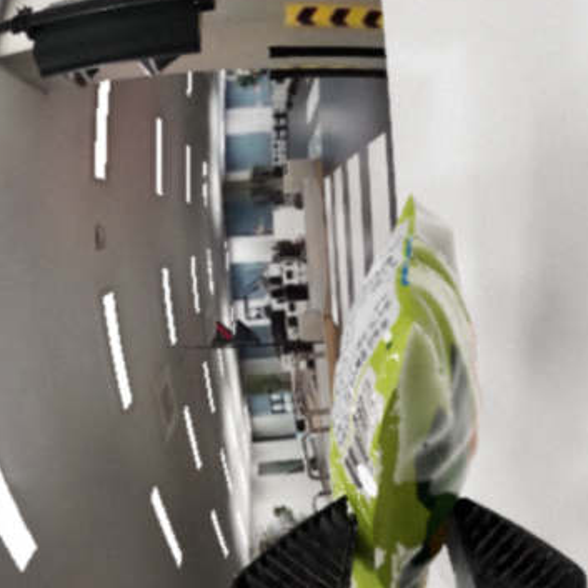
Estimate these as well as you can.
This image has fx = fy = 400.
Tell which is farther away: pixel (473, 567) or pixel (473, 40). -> I think pixel (473, 40).
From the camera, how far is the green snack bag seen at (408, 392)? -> Estimated at 0.064 metres.
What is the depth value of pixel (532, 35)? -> Pixel (532, 35) sits about 0.179 metres away.
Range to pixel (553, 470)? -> Pixel (553, 470) sits about 0.214 metres away.
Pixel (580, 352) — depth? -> Somewhere near 0.186 metres.
